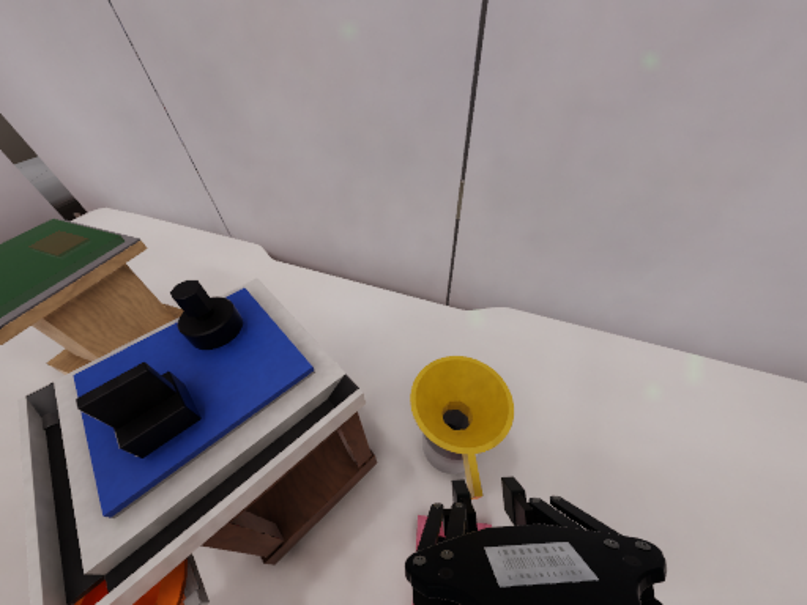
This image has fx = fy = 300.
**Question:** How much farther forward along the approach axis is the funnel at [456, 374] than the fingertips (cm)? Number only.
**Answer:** 6

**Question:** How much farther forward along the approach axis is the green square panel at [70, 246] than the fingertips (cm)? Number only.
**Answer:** 7

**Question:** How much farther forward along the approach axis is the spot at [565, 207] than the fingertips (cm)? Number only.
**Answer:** 9

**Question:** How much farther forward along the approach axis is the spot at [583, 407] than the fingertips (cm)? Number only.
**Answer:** 13

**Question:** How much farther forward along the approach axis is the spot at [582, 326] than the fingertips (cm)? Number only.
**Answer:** 19

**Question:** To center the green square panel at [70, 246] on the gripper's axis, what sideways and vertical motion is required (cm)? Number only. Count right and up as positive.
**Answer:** (-34, 17)

